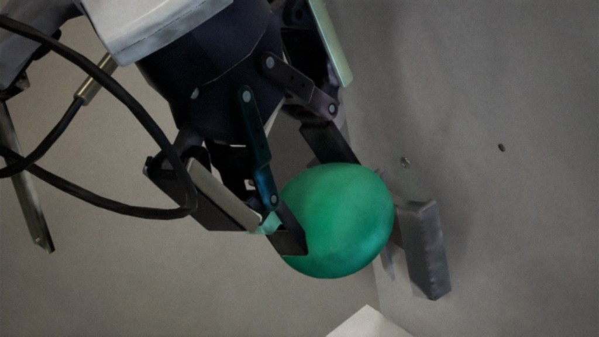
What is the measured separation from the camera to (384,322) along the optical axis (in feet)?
4.785

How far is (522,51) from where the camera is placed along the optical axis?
118.2 cm

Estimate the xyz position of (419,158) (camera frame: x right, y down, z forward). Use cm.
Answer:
(6.8, -0.6, 132.1)

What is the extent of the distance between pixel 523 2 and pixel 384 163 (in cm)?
22.2

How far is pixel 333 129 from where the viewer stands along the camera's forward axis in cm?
123.2

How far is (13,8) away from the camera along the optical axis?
1183 mm

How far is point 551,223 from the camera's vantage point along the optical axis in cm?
125.2

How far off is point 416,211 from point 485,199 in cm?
5.2

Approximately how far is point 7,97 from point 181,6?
267 millimetres

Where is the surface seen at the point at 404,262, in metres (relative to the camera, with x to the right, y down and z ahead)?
(0.064, 0.057, 1.404)

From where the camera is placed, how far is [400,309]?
144.2 centimetres

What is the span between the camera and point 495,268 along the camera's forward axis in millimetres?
1325

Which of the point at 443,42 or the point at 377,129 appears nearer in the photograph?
the point at 443,42

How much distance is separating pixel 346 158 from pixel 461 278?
0.509 feet

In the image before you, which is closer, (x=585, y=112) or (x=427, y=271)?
(x=585, y=112)

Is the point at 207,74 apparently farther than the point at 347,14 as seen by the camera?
No

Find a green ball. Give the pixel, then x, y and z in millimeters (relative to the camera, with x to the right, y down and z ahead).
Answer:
[357,230], at (30, 32, 1213)

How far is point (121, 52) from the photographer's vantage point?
1.070 metres
